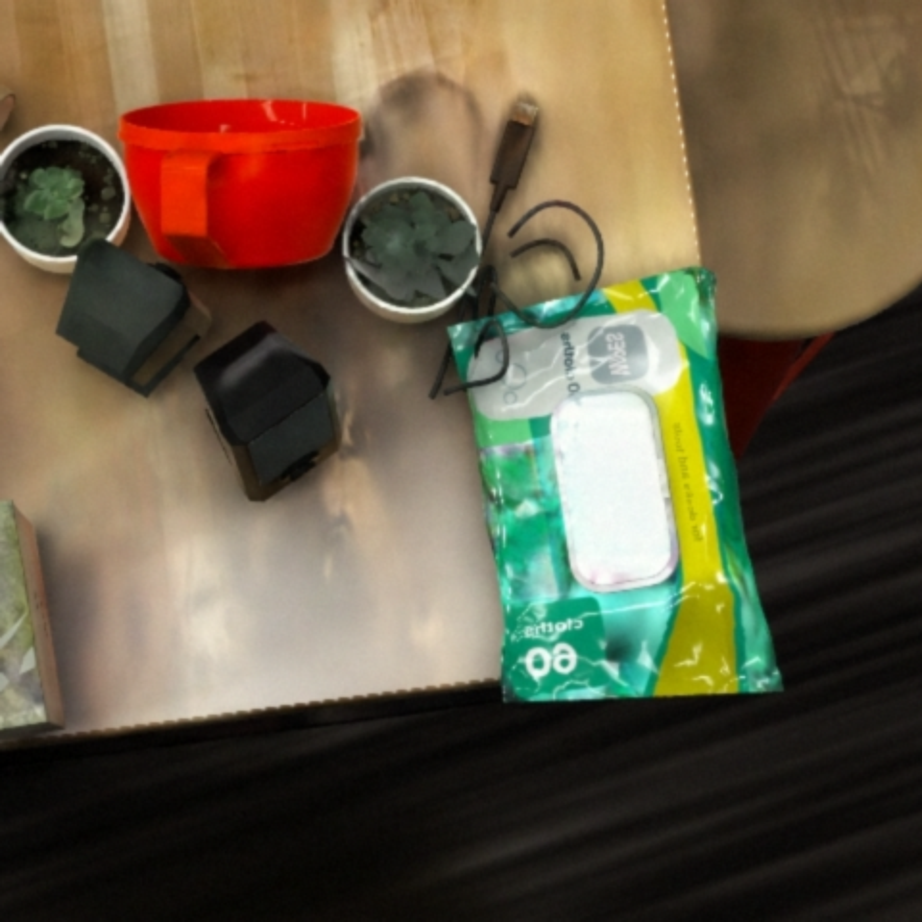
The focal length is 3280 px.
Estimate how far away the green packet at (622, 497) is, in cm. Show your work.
True size ≈ 15.0 cm
Edges: (484, 520), (737, 478)
Size in the image = √((737 − 484)² + (520 − 478)²) = 256 px
Distance = focal length × true size / size in the image = 3280 × 15.0 / 256 = 192.2 cm
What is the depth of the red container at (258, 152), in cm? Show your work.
True size ≈ 12.6 cm
Edges: (129, 184), (352, 184)
Size in the image = 352 − 129 = 223 px
Distance = focal length × true size / size in the image = 3280 × 12.6 / 223 = 185.3 cm
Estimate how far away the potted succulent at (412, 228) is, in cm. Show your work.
True size ≈ 8.5 cm
Edges: (412, 176), (412, 322)
Size in the image = 322 − 176 = 146 px
Distance = focal length × true size / size in the image = 3280 × 8.5 / 146 = 191.0 cm
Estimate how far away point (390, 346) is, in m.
1.943
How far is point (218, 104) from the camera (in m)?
1.936
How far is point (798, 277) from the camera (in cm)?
230.2
